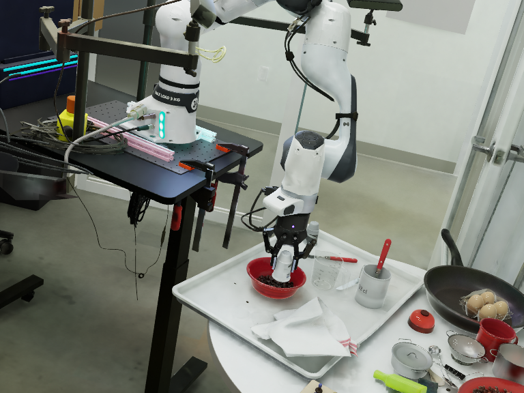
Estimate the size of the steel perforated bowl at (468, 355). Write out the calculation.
Physical size ~ 8.0 cm
Edge pixels: (465, 335), (470, 365)
Size in the image = sqrt((470 - 465)**2 + (365 - 335)**2) = 30 px
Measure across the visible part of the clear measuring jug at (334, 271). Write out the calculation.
Physical size ~ 10.5 cm
Edge pixels: (312, 268), (350, 274)
Size in the image = sqrt((350 - 312)**2 + (274 - 268)**2) = 38 px
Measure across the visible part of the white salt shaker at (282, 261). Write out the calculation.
Physical size ~ 7.9 cm
Edge pixels: (280, 281), (284, 250)
Size in the image = sqrt((284 - 280)**2 + (281 - 250)**2) = 31 px
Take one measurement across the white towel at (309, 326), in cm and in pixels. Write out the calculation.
Physical size ~ 22.5 cm
Edge pixels: (253, 326), (345, 326)
Size in the image = 345 - 253 = 92 px
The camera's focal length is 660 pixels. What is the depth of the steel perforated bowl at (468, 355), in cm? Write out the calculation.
Depth = focal length * physical size / size in the image = 660 * 8.0 / 30 = 176.0 cm
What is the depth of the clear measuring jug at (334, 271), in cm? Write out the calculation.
Depth = focal length * physical size / size in the image = 660 * 10.5 / 38 = 182.4 cm
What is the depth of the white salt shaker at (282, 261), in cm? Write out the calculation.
Depth = focal length * physical size / size in the image = 660 * 7.9 / 31 = 168.2 cm
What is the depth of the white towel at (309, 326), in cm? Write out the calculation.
Depth = focal length * physical size / size in the image = 660 * 22.5 / 92 = 161.4 cm
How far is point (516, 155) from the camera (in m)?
2.415
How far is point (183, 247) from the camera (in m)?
1.964
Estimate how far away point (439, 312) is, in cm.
181.1
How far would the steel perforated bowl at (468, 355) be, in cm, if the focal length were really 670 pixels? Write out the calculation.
Depth = focal length * physical size / size in the image = 670 * 8.0 / 30 = 178.7 cm
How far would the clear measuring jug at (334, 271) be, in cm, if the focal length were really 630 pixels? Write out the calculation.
Depth = focal length * physical size / size in the image = 630 * 10.5 / 38 = 174.1 cm
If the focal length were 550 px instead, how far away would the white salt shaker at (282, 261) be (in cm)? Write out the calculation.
Depth = focal length * physical size / size in the image = 550 * 7.9 / 31 = 140.2 cm
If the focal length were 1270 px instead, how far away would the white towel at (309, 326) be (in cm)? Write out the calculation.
Depth = focal length * physical size / size in the image = 1270 * 22.5 / 92 = 310.6 cm
